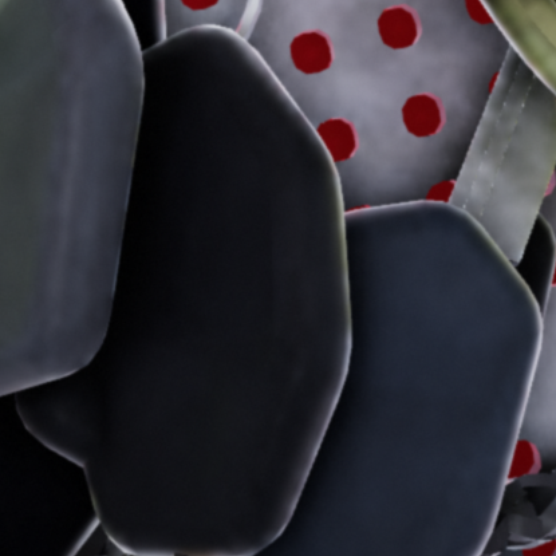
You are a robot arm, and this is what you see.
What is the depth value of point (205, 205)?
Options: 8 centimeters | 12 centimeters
8 centimeters
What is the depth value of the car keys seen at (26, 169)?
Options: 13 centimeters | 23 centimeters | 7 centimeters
7 centimeters
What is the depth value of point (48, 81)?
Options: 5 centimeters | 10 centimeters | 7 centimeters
7 centimeters
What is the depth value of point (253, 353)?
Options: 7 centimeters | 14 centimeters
7 centimeters
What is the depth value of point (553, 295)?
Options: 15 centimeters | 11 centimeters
11 centimeters
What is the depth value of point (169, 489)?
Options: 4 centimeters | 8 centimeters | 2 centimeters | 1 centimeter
8 centimeters
